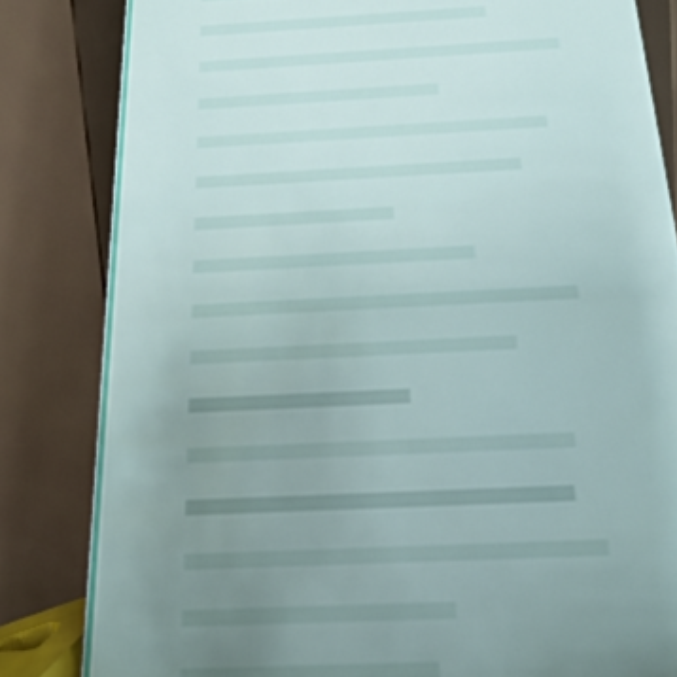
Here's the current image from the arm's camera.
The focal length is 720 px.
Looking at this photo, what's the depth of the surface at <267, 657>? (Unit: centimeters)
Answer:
Approx. 7.6 centimeters.
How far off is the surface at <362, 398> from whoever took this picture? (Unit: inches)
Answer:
Approx. 3.2 inches.
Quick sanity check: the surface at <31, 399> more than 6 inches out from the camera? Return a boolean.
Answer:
False
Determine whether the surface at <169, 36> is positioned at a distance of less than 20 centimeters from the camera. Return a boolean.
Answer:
True
